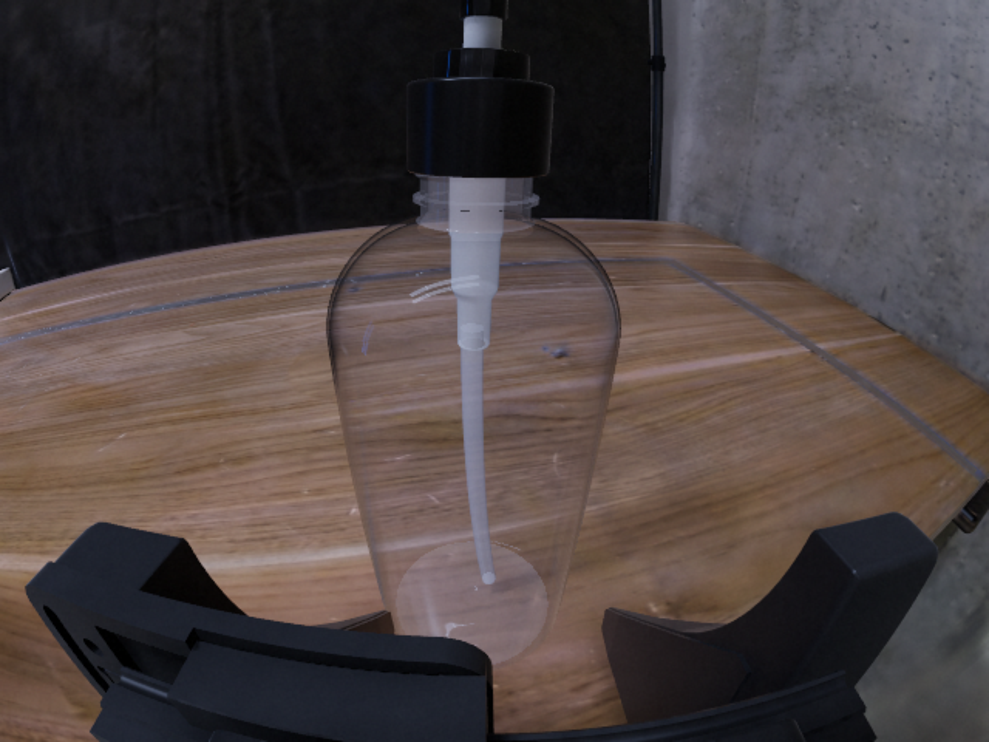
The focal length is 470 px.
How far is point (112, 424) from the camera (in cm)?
25.2
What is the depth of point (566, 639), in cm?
16.0
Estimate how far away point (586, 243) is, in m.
0.657
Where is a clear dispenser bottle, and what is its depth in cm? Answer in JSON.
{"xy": [456, 452], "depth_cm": 8.8}
